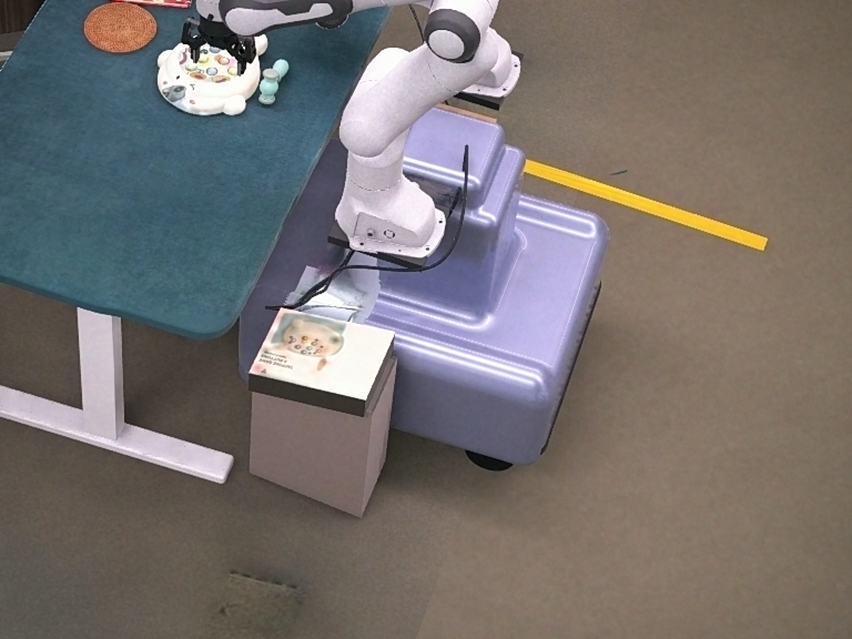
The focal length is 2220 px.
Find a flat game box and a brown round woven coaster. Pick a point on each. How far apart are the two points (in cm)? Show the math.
Flat game box: at (311, 354), depth ≈ 467.0 cm
Brown round woven coaster: at (130, 22), depth ≈ 484.7 cm
Gap in the image plane ≈ 82.7 cm
Depth gap = 484.7 − 467.0 = 17.7 cm
Total distance = √(gap in the image plane² + depth gap²) = √(82.7² + 17.7²) = 84.6 cm
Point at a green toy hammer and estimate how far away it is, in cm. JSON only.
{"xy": [273, 79], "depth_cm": 468.2}
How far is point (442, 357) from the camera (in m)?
4.771
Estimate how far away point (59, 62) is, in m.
4.757
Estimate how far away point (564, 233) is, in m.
5.045
